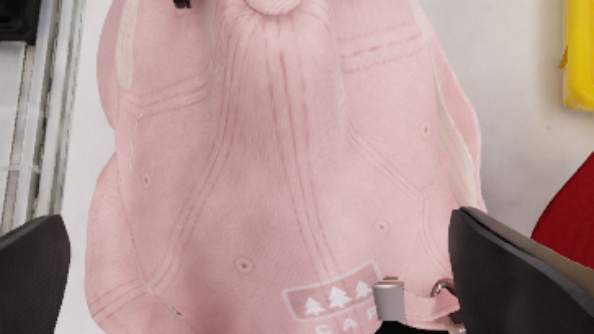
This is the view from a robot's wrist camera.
Straight-line distance, gripper fingertips to point (413, 63)?
(A) 0.061 m
(B) 0.128 m
(C) 0.014 m
(D) 0.029 m
Answer: B
Relative to my fingertips, how far to the side is point (179, 131)?
(A) 0.028 m to the right
(B) 0.028 m to the left
Answer: B
L/R offset to point (390, 295) from the tips?
(A) 0.040 m to the right
(B) 0.040 m to the left
Answer: A
